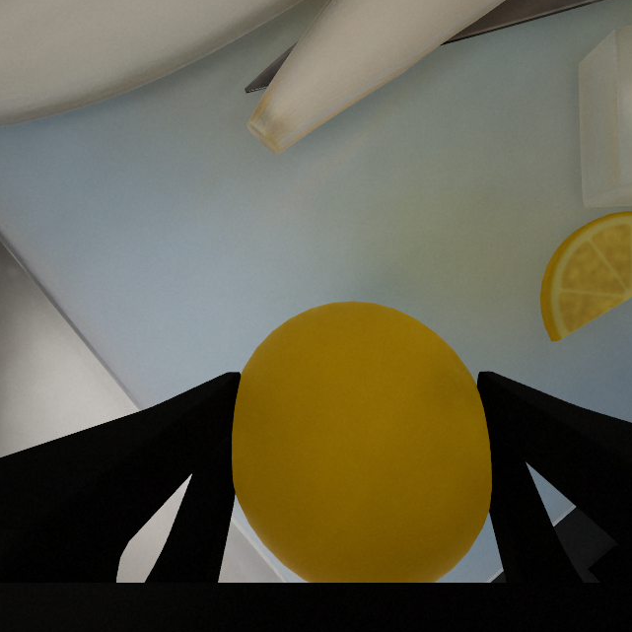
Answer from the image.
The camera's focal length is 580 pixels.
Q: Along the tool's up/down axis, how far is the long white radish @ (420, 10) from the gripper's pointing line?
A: Just 7.7 cm up.
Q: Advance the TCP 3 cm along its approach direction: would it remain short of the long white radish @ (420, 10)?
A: yep
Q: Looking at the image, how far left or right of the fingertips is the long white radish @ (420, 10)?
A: My estimate is 1.6 cm right.
